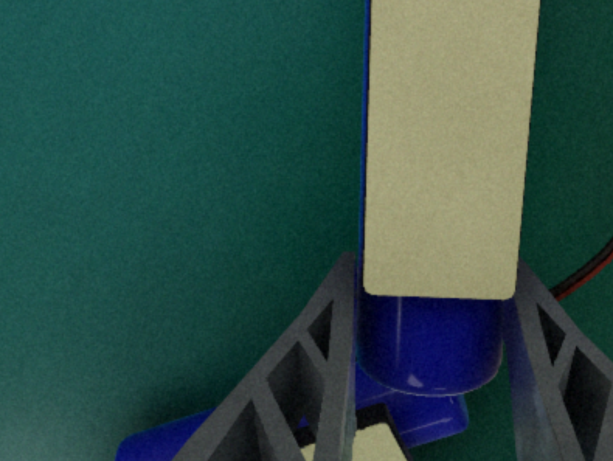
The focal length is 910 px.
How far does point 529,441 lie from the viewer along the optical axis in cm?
8.9

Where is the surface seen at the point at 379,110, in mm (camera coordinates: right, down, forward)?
(7, -12, 87)

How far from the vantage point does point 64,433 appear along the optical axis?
18.3cm

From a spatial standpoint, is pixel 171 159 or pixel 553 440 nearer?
pixel 553 440

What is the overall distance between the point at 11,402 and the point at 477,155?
4.99 inches

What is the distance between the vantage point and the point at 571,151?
0.155 meters

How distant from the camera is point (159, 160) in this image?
16.3 centimetres

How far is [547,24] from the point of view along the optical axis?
14.9 cm

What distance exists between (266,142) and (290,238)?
0.018 m

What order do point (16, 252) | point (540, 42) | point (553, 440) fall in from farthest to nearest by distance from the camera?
point (16, 252), point (540, 42), point (553, 440)

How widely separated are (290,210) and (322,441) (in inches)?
3.43

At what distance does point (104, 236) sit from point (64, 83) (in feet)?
0.093

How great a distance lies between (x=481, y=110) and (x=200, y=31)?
0.264 feet

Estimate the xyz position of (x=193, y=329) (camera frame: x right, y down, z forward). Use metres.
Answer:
(-0.021, 0.019, 0.173)

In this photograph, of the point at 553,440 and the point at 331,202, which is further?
the point at 331,202

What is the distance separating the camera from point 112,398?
7.07 inches

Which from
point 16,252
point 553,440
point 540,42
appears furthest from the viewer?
point 16,252

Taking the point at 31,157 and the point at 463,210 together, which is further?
the point at 31,157

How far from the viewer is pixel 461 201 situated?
0.089m

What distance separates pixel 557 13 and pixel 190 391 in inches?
3.84

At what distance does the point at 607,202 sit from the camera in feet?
0.517

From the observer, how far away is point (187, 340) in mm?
174

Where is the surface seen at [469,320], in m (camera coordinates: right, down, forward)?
(0.018, 0.010, 0.098)
